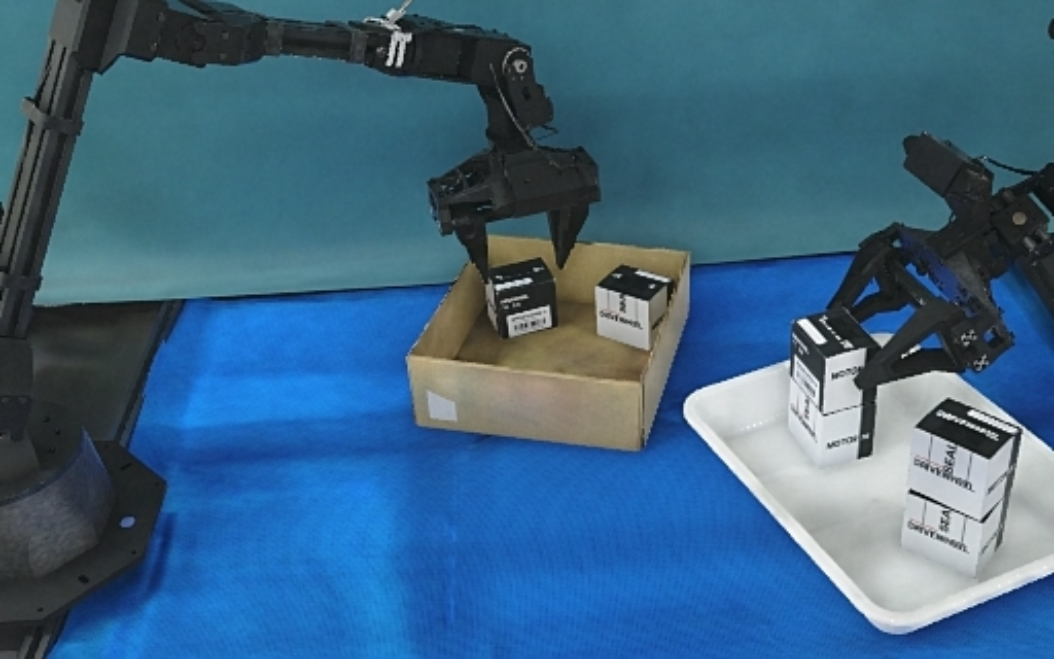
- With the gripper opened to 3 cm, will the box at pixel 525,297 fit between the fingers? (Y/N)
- N
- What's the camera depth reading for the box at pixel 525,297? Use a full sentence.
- Looking through the camera, the box at pixel 525,297 is about 121 cm away.
